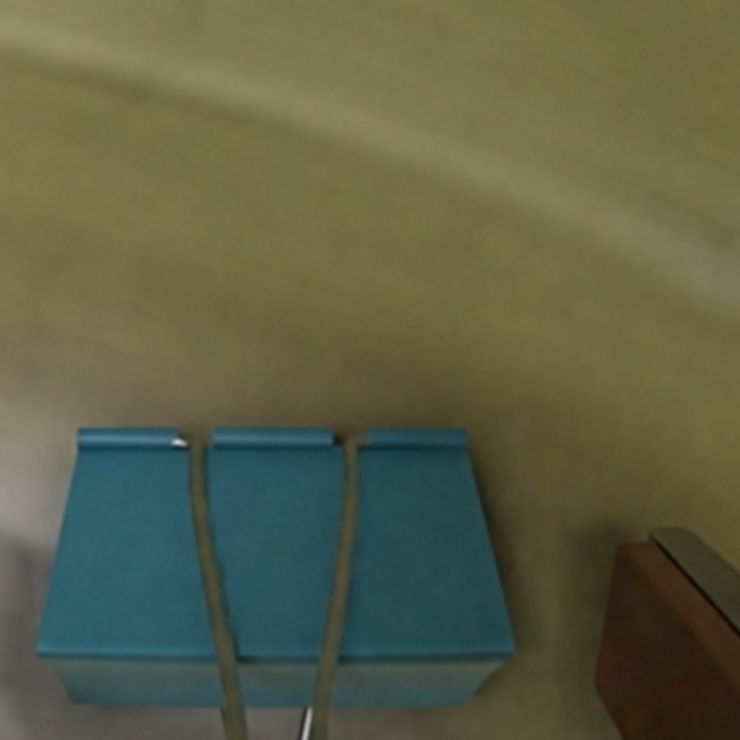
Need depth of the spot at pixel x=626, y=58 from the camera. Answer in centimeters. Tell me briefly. The z-distance from the camera to the spot at pixel x=626, y=58 is 11.2 cm.
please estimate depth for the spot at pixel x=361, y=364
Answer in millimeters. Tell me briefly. The camera sees the spot at pixel x=361, y=364 at a depth of 97 mm.
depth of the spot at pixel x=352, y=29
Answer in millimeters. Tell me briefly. The camera sees the spot at pixel x=352, y=29 at a depth of 107 mm.
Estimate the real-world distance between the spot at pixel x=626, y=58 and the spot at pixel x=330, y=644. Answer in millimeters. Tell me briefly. The spot at pixel x=626, y=58 and the spot at pixel x=330, y=644 are 84 mm apart.
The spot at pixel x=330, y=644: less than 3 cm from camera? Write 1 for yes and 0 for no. 0
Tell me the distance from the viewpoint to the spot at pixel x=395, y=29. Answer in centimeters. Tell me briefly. The spot at pixel x=395, y=29 sits 10.8 cm from the camera.
